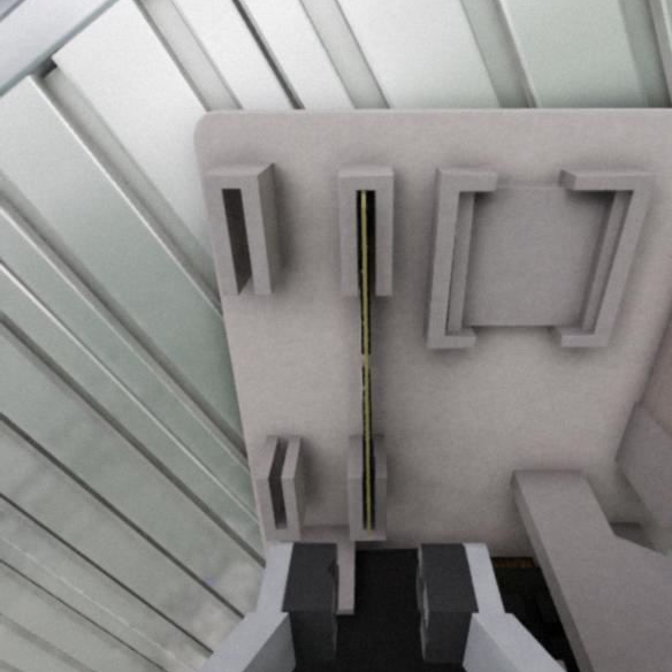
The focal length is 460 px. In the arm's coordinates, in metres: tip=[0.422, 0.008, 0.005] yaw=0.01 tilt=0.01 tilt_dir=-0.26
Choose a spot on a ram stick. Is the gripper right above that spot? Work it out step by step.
Ram stick: at (367, 448)
Going straight down, the gripper lands at: (371, 368)
Gap right in the image ≈ -0.002 m
Gap up in the image ≈ -0.014 m
Image right, in the arm's axes = (cos(yaw), sin(yaw)) = (cos(0.01), sin(0.01)) = (1.000, 0.010)
Image up, in the arm's axes = (-sin(yaw), cos(yaw)) = (-0.010, 1.000)
Move = gap right · image right + gap up · image up = -0.002 · (1.000, 0.010) + (-0.014) · (-0.010, 1.000) = (-0.002, -0.014) m
Target = tip + move = (0.422, 0.008) + (-0.002, -0.014) = (0.420, -0.006) m
Distance to move = √((-0.002)² + (-0.014)²) = 0.014 m
Lined up (within 0.02 m)? 0.014 < 0.02, so yes
